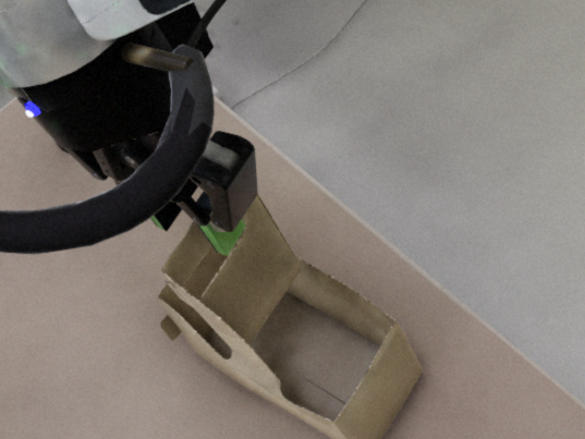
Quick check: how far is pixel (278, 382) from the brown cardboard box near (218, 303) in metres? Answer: 0.07 m
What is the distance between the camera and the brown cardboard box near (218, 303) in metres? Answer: 0.57 m
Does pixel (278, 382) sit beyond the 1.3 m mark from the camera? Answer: nope
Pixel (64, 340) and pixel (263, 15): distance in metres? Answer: 1.64 m
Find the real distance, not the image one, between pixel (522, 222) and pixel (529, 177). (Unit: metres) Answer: 0.11 m
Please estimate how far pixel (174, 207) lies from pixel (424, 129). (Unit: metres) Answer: 1.46 m
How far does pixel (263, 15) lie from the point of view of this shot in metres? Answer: 2.27 m
